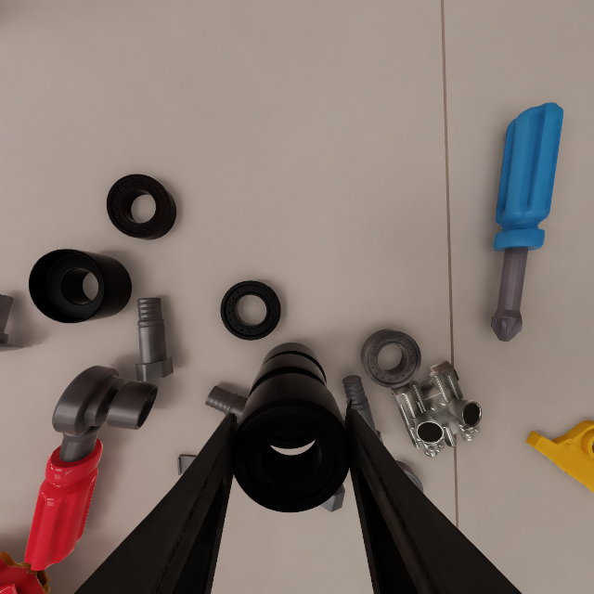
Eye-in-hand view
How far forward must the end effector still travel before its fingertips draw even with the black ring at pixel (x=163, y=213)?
0.091 m from the fingertips.
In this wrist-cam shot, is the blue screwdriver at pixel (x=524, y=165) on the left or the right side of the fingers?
The blue screwdriver at pixel (x=524, y=165)? right.
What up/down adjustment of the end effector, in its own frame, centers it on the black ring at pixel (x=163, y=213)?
That's 0.078 m up, gripper frame.
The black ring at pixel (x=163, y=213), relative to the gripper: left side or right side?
Looks like left.
